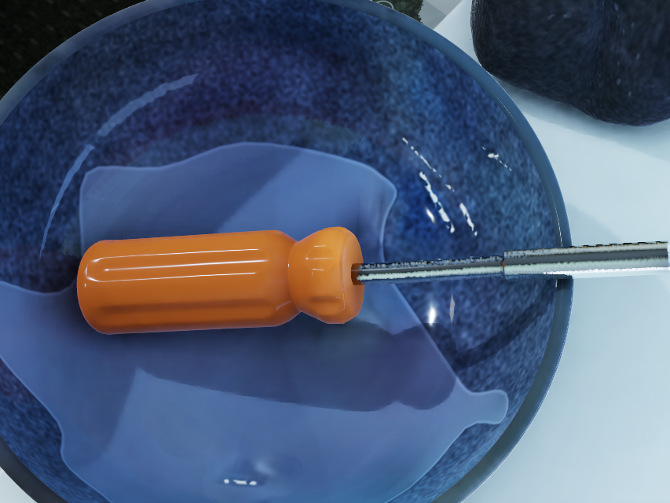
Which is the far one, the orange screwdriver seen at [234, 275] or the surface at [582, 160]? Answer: the surface at [582, 160]
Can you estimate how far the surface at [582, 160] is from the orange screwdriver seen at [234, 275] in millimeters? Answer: 152 mm
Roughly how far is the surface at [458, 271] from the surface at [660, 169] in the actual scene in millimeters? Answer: 128 mm
